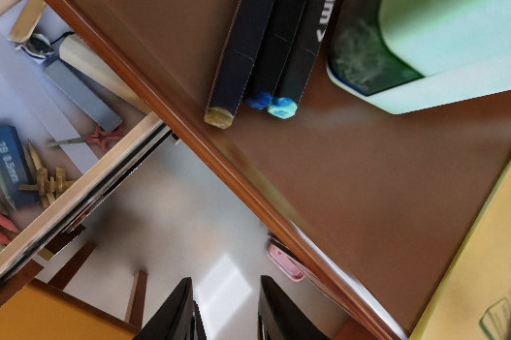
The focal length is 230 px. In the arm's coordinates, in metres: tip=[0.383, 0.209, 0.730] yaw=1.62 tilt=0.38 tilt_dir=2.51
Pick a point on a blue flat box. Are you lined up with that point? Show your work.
Blue flat box: pixel (11, 143)
Spot straight below the gripper: (167, 178)
Gap right in the image ≈ -0.199 m
Gap up in the image ≈ 0.080 m
Image right, in the arm's axes = (cos(yaw), sin(yaw)) = (cos(1.62), sin(1.62)) = (-0.049, 0.999)
Image up, in the arm's axes = (-sin(yaw), cos(yaw)) = (-0.999, -0.049)
Move = gap right · image right + gap up · image up = -0.199 · (-0.049, 0.999) + 0.080 · (-0.999, -0.049) = (-0.070, -0.203) m
Target = tip + move = (0.383, 0.209) + (-0.070, -0.203) = (0.313, 0.006) m
Length of the move = √((-0.070)² + (-0.203)²) = 0.215 m
Lined up (within 0.02 m)? 0.215 ≥ 0.02, so no
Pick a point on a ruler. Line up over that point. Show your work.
Ruler: pixel (44, 107)
Spot straight below the gripper: (167, 178)
Gap right in the image ≈ -0.167 m
Gap up in the image ≈ 0.129 m
Image right, in the arm's axes = (cos(yaw), sin(yaw)) = (cos(1.62), sin(1.62)) = (-0.049, 0.999)
Image up, in the arm's axes = (-sin(yaw), cos(yaw)) = (-0.999, -0.049)
Move = gap right · image right + gap up · image up = -0.167 · (-0.049, 0.999) + 0.129 · (-0.999, -0.049) = (-0.121, -0.173) m
Target = tip + move = (0.383, 0.209) + (-0.121, -0.173) = (0.262, 0.036) m
Length of the move = √((-0.121)² + (-0.173)²) = 0.211 m
Lined up to begin with (within 0.02 m)? 0.211 ≥ 0.02, so no
